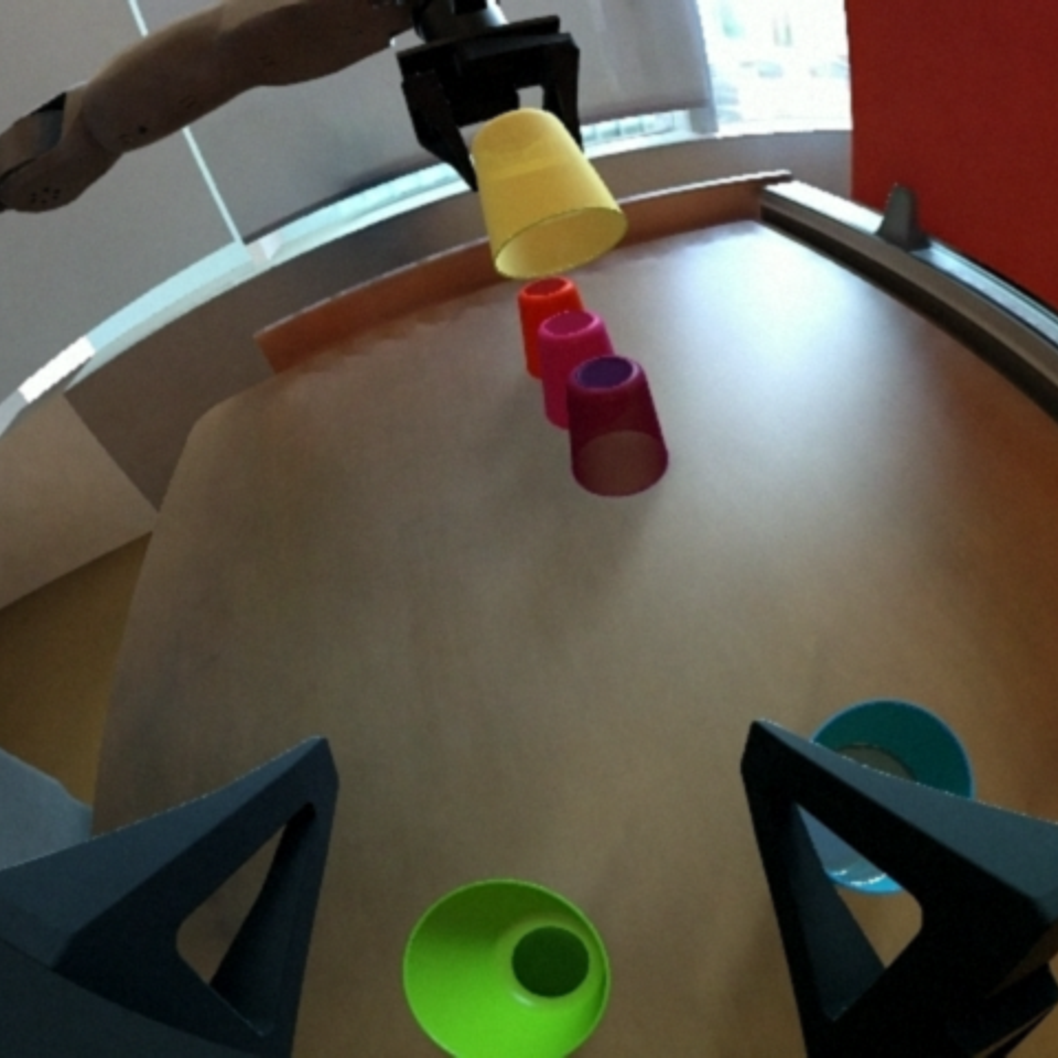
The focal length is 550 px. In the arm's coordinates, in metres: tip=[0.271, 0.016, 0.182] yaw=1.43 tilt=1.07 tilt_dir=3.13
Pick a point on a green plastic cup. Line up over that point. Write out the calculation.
Green plastic cup: at (461, 984)
Spot straight below the gripper: (621, 857)
Error right in the picture ≈ -0.069 m
Error up in the picture ≈ -0.063 m
Picture right, in the arm's axes = (cos(yaw), sin(yaw)) = (cos(1.43), sin(1.43)) = (0.140, 0.990)
Picture up, in the arm's axes = (-sin(yaw), cos(yaw)) = (-0.990, 0.140)
Move = error right · picture right + error up · picture up = -0.069 · (0.140, 0.990) + (-0.063) · (-0.990, 0.140) = (0.053, -0.077) m
Target = tip + move = (0.271, 0.016) + (0.053, -0.077) = (0.324, -0.061) m
Length of the move = √(0.053² + (-0.077)²) = 0.093 m
Lined up before the move (within 0.02 m)? 0.093 ≥ 0.02, so no
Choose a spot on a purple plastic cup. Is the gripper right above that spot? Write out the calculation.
Purple plastic cup: at (622, 408)
Spot straight below the gripper: (621, 857)
Error right in the picture ≈ 0.037 m
Error up in the picture ≈ 0.255 m
Picture right, in the arm's axes = (cos(yaw), sin(yaw)) = (cos(1.43), sin(1.43)) = (0.140, 0.990)
Picture up, in the arm's axes = (-sin(yaw), cos(yaw)) = (-0.990, 0.140)
Move = error right · picture right + error up · picture up = 0.037 · (0.140, 0.990) + 0.255 · (-0.990, 0.140) = (-0.247, 0.072) m
Target = tip + move = (0.271, 0.016) + (-0.247, 0.072) = (0.024, 0.088) m
Length of the move = √((-0.247)² + 0.072²) = 0.257 m
Lined up (within 0.02 m)? 0.257 ≥ 0.02, so no
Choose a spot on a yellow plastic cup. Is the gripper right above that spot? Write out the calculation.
Yellow plastic cup: at (552, 223)
Spot straight below the gripper: (621, 857)
Error right in the picture ≈ 0.018 m (as if seen from straight overhead; perspective puts the point's pixel left of the landing spot)
Error up in the picture ≈ 0.303 m
Picture right, in the arm's axes = (cos(yaw), sin(yaw)) = (cos(1.43), sin(1.43)) = (0.140, 0.990)
Picture up, in the arm's axes = (-sin(yaw), cos(yaw)) = (-0.990, 0.140)
Move = error right · picture right + error up · picture up = 0.018 · (0.140, 0.990) + 0.303 · (-0.990, 0.140) = (-0.297, 0.060) m
Target = tip + move = (0.271, 0.016) + (-0.297, 0.060) = (-0.026, 0.076) m
Length of the move = √((-0.297)² + 0.060²) = 0.303 m
Lined up (within 0.02 m)? 0.303 ≥ 0.02, so no
